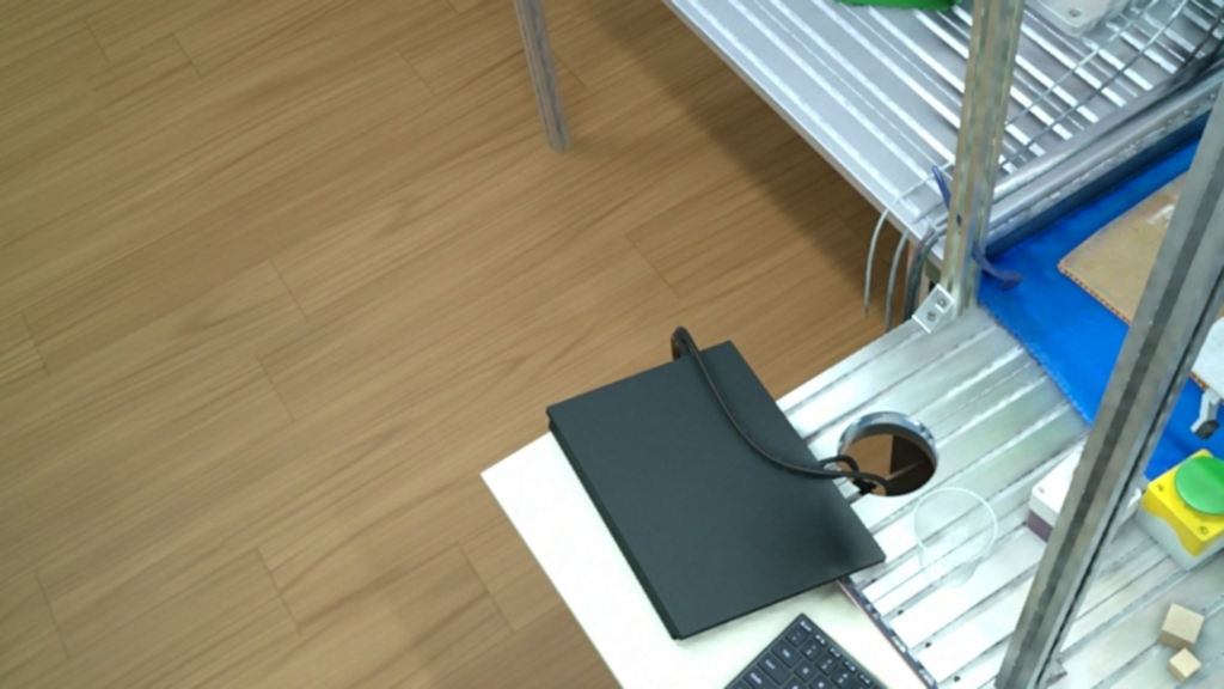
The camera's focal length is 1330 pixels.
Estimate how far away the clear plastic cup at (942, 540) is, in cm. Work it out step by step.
True size ≈ 9.3 cm
Opposite edges: (922, 572), (975, 493)
Size in pixels = √((975 − 922)² + (572 − 493)²) = 95 px
Depth = focal length × true size ÷ size in pixels = 1330 × 9.3 ÷ 95 = 130.2 cm
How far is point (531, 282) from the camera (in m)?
2.51
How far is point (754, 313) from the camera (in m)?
2.41
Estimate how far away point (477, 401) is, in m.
2.37
